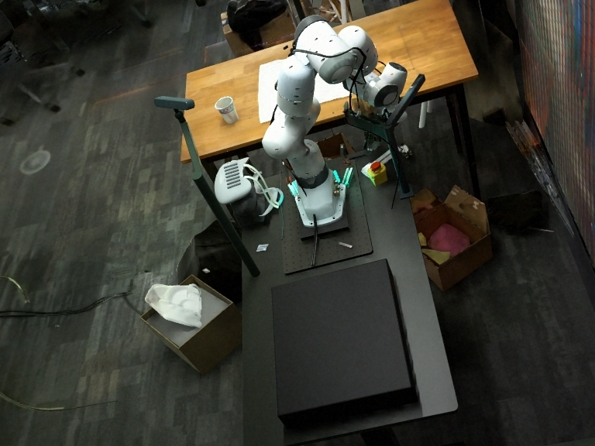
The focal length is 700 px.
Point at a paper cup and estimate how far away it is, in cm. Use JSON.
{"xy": [225, 104], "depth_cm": 285.3}
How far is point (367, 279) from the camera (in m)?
2.136
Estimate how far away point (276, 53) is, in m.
3.093
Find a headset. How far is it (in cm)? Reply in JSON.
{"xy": [238, 185], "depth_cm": 244.4}
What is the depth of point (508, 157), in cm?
342.4
